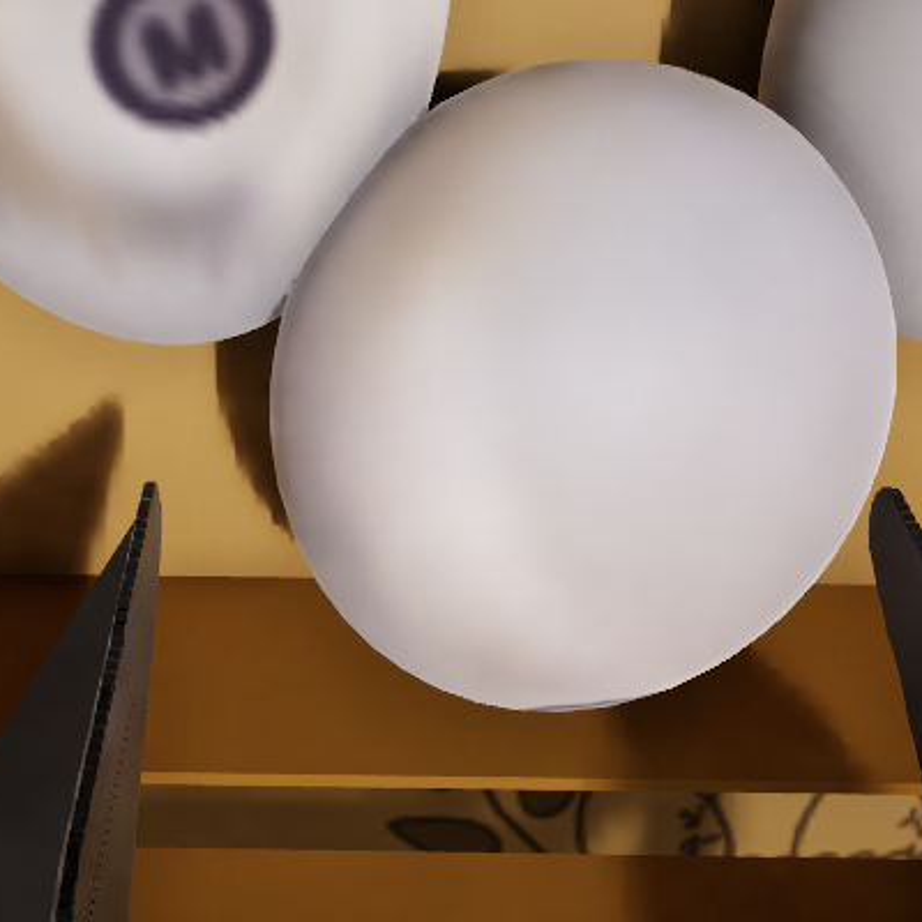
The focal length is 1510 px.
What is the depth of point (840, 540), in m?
0.10
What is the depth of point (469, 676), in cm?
10.5
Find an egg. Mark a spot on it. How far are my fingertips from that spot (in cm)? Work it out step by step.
Where the fingertips would meet: pixel (516, 510), depth ≈ 10.6 cm
Egg: pixel (662, 277), depth ≈ 8.6 cm
Forward = object depth − fingertip depth = 8.6 − 10.6 = -2.0 cm
Right of the fingertips ≈ 0.6 cm
Down from the fingertips ≈ -1.4 cm
Straight-line distance = √(forward² + right² + down²) = √((-2.0)² + 0.6² + (-1.4)²) = 2.5 cm
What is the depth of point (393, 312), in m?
0.09
